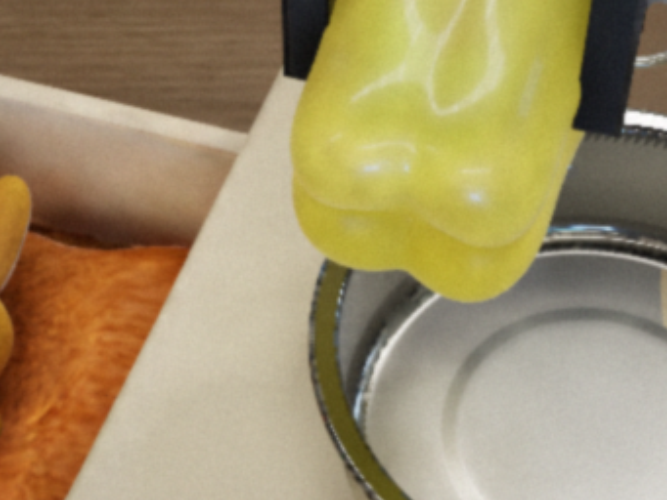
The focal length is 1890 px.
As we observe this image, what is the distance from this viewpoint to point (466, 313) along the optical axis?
346mm

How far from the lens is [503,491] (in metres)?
0.324

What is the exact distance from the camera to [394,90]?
0.257 meters

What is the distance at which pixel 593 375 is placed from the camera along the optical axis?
338 mm

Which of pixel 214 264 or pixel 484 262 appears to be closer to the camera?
pixel 484 262

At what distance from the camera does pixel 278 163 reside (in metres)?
0.370

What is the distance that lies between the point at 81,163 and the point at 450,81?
0.541 feet

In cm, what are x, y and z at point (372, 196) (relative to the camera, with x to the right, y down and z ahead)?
(0.5, -0.7, 26.0)

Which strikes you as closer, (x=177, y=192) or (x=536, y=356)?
(x=536, y=356)

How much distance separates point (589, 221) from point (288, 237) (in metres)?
0.057

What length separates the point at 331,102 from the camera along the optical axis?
258mm

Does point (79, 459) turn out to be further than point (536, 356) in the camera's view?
Yes

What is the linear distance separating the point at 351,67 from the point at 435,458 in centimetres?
9.3

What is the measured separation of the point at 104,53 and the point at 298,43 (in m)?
0.268

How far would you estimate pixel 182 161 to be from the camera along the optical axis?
0.395 metres

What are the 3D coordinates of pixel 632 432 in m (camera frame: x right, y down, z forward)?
(0.052, 0.032, 0.331)

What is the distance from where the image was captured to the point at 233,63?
53.5 centimetres
